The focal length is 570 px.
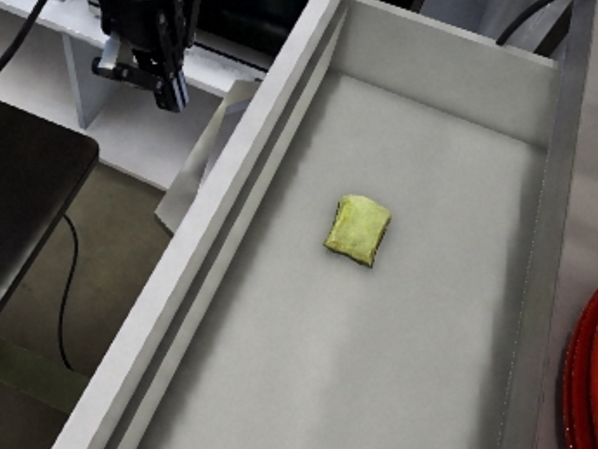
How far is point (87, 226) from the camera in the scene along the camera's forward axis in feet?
4.165

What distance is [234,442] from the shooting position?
18.90 inches

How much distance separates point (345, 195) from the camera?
0.617m

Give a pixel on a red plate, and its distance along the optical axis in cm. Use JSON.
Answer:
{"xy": [569, 429], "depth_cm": 30.4}

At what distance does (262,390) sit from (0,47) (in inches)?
49.47

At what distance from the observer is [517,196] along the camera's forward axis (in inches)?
25.99

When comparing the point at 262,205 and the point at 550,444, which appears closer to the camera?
the point at 550,444

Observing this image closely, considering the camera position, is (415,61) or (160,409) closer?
(160,409)

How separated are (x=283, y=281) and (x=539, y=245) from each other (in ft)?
0.739

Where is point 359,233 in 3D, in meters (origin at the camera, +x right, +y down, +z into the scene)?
(0.054, 0.006, 0.580)

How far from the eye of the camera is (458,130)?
27.19 inches

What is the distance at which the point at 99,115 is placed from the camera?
1300mm

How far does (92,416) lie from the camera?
0.316 meters

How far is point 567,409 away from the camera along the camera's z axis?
30.9 cm

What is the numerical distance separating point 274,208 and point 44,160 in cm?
23.3

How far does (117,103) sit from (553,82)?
999mm

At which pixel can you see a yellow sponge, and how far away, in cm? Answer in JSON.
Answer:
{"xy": [368, 215], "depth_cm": 59.2}

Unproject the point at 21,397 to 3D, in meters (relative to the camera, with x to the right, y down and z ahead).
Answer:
(-0.540, 0.337, 1.075)
